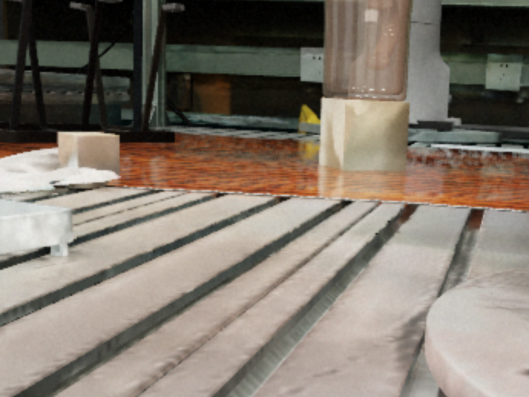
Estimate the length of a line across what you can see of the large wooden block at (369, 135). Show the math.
True span ≈ 8.0 cm
Edge pixels: (320, 133), (407, 137)
Apparent span = sqrt((407 - 320)^2 + (137 - 133)^2) = 87 px
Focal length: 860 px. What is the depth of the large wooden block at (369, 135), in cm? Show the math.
Depth = focal length * true span / apparent span = 860 * 8.0 / 87 = 79.1 cm
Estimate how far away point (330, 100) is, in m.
0.75
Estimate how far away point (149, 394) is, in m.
0.19
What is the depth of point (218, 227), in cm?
43.2
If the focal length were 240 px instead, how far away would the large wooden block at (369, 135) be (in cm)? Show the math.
Depth = focal length * true span / apparent span = 240 * 8.0 / 87 = 22.1 cm
